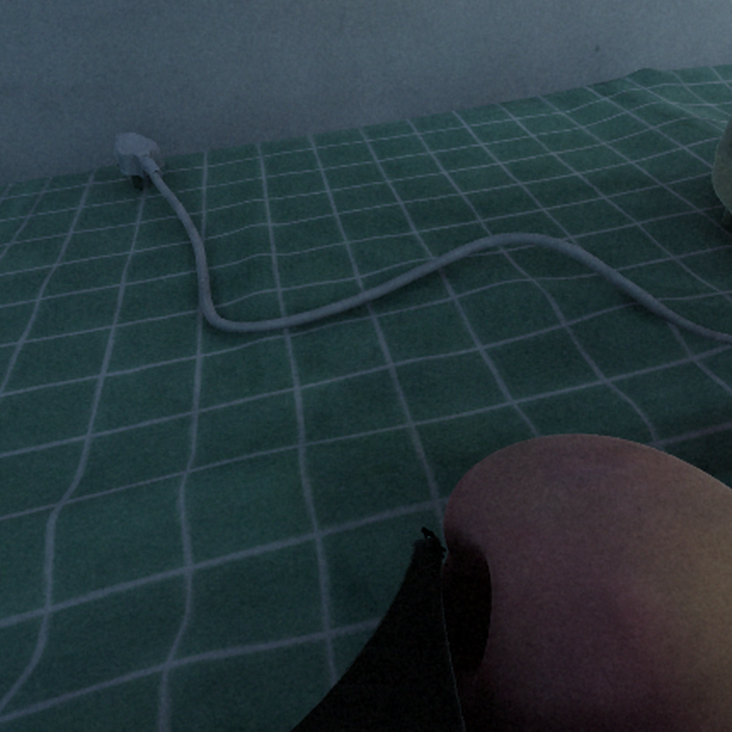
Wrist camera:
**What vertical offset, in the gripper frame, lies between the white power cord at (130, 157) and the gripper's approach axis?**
Jog 14.6 cm up.

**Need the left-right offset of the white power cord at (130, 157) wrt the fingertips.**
Close to 24.5 cm to the left.

